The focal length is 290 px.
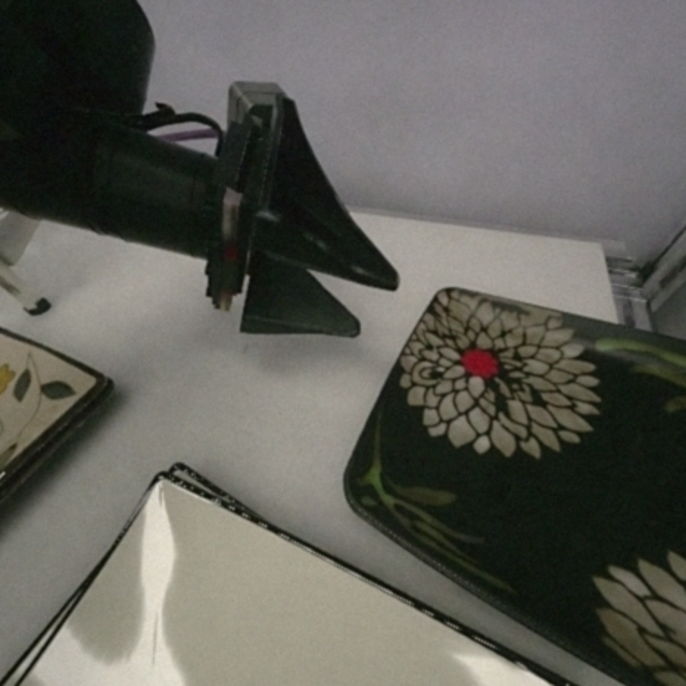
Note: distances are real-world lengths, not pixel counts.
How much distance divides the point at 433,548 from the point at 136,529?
0.145 meters

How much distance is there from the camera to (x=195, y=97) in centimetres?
44.7

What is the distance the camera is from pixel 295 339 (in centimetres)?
26.8

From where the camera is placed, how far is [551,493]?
16.0 cm

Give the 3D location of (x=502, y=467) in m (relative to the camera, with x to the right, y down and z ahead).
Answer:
(0.087, 0.072, 0.169)

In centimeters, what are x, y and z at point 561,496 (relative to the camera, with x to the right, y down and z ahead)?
(11.2, 8.2, 15.9)

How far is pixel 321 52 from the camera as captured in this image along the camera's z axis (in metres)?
0.356

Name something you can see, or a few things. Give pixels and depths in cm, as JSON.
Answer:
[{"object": "black square plate", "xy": [649, 554], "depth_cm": 14.2}]

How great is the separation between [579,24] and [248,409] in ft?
1.389

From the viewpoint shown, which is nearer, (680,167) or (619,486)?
(619,486)

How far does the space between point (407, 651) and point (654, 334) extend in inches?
9.40

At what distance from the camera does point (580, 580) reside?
0.436ft

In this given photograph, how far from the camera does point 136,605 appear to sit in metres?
0.119

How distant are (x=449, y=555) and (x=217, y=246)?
17.4 cm

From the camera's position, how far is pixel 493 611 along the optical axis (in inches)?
5.54

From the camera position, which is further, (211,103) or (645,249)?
(211,103)

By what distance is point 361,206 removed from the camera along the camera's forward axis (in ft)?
1.513
